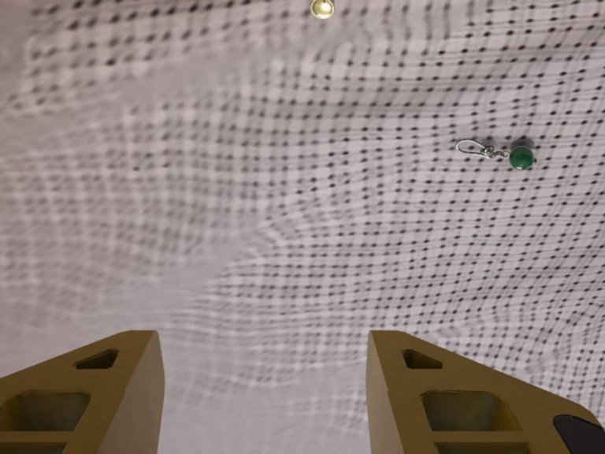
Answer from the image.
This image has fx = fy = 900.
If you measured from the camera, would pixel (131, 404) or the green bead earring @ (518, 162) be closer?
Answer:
pixel (131, 404)
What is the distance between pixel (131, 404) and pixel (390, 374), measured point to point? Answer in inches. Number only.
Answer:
1.4
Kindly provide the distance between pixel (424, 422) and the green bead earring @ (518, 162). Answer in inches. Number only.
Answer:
10.3
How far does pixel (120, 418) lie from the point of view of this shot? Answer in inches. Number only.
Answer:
4.6
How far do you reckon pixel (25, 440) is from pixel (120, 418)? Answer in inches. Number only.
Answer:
0.5
